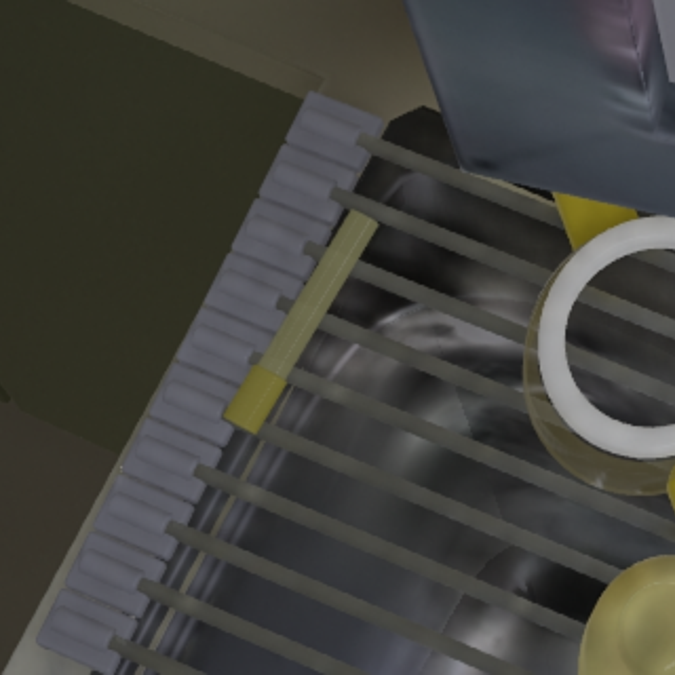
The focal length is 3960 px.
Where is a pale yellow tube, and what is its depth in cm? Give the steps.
Location: (340, 258)
Opposite edges: (239, 425), (365, 215)
Apparent size = sqrt((365 - 239)**2 + (425 - 215)**2) = 245 px
Physical size ~ 7.8 cm
Depth = focal length * physical size / apparent size = 3960 * 7.8 / 245 = 126.1 cm
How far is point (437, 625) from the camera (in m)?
1.40
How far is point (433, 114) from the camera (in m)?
1.26
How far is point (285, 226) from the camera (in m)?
1.25
